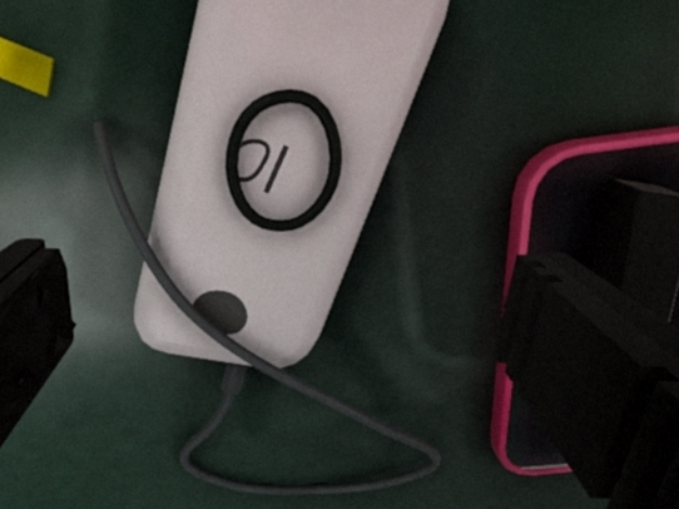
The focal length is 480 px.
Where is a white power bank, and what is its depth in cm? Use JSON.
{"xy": [346, 39], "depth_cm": 14.1}
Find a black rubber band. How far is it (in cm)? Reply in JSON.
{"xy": [259, 102], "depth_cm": 14.3}
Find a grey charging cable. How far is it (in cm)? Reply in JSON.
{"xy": [247, 356], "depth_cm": 17.5}
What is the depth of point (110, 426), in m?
0.227
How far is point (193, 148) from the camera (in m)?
0.152
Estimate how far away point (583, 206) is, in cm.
18.0
